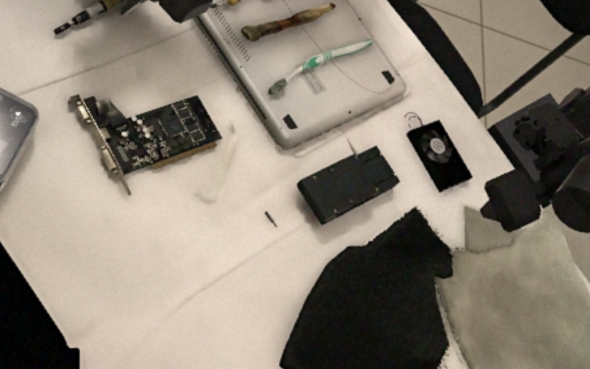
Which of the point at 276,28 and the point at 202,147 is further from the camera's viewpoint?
the point at 276,28

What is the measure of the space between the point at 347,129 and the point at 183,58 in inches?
9.08

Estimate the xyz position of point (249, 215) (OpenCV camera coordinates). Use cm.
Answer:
(-5.3, 3.7, 106.6)

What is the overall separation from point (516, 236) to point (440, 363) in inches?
9.20

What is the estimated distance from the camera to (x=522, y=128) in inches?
39.24

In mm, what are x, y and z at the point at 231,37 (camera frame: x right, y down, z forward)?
(-80, -186, 1145)

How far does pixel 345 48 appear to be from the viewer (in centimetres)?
120.2

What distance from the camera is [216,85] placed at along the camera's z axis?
1.13 m

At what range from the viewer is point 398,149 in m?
1.20

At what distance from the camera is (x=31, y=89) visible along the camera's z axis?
102.2 centimetres

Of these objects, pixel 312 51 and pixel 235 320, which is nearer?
pixel 235 320

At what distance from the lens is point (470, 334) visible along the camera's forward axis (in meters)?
1.12

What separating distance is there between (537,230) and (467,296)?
17.1 cm

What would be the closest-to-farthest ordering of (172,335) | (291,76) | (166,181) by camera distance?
(172,335) → (166,181) → (291,76)

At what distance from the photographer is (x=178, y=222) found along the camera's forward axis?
102.5cm

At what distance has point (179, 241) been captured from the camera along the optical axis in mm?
1015

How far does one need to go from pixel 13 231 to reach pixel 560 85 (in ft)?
6.60
